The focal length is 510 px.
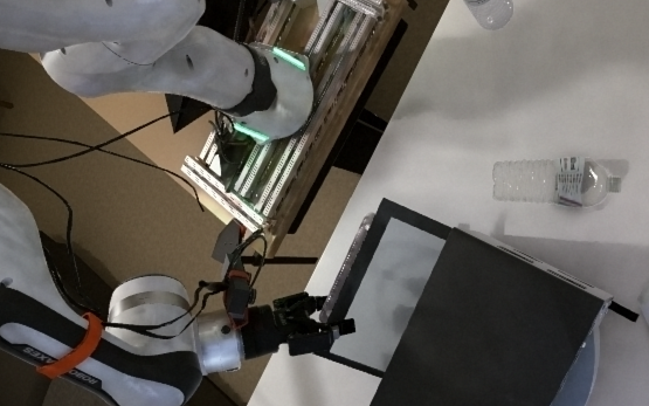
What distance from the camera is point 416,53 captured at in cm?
179.2

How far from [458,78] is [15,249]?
68.3 centimetres

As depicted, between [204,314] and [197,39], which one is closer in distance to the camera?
[204,314]

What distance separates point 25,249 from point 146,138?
2.778 feet

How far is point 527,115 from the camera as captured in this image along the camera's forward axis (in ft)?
2.631

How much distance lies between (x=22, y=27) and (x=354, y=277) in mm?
506

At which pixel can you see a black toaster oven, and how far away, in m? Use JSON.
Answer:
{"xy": [436, 303], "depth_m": 0.635}

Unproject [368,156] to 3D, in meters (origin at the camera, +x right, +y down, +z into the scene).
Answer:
(0.108, -0.106, 1.180)

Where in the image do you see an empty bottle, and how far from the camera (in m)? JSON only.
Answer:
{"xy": [584, 188], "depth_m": 0.705}

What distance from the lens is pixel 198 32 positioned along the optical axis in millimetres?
827

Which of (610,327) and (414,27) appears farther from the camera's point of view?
(414,27)

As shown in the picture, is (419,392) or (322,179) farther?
(322,179)

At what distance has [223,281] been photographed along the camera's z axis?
2.349 ft

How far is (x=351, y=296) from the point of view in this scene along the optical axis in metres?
0.805

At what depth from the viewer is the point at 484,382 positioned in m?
0.585

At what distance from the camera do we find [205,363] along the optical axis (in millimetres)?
728

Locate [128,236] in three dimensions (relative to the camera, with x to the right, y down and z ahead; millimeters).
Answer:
(-891, 167, 2547)

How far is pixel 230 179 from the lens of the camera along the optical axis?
1.085 m

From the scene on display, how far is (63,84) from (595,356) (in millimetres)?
788
